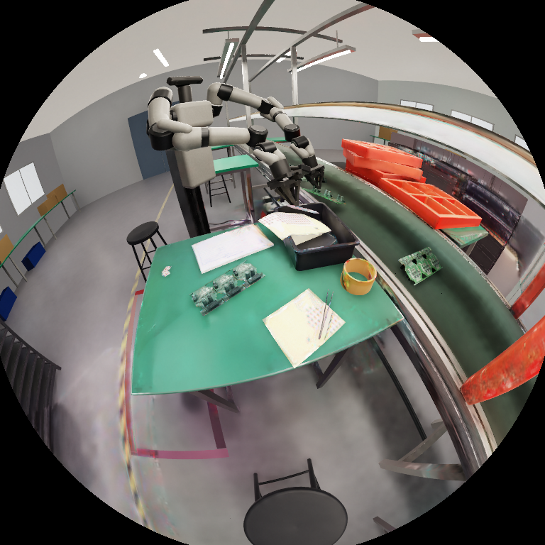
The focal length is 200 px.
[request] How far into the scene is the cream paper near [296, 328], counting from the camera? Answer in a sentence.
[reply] I'd estimate 38.1cm.
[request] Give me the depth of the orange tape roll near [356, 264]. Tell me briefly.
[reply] Close to 46.5cm.
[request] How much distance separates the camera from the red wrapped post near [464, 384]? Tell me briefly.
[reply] Maybe 20.5cm.
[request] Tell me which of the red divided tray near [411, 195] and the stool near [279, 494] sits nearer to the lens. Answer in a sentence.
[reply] The stool sits closer.
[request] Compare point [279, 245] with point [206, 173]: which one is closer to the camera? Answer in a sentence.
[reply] The nearer one is point [279, 245].
